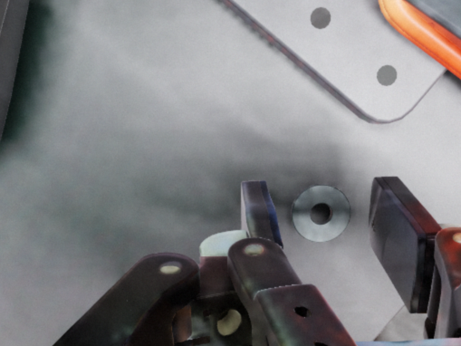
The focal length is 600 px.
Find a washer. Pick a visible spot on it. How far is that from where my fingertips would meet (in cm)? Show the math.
Where the fingertips would meet: pixel (316, 209), depth ≈ 17.6 cm
Washer: pixel (340, 205), depth ≈ 19.1 cm
Ahead = object depth − fingertip depth = 19.1 − 17.6 = 1.5 cm
Right of the fingertips ≈ 1.0 cm
Down from the fingertips ≈ -0.1 cm
Total distance = √(ahead² + right² + down²) = √(1.5² + 1.0² + (-0.1)²) = 1.8 cm
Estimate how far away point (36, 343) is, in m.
0.20
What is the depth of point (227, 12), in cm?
18.1
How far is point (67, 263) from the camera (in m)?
0.20
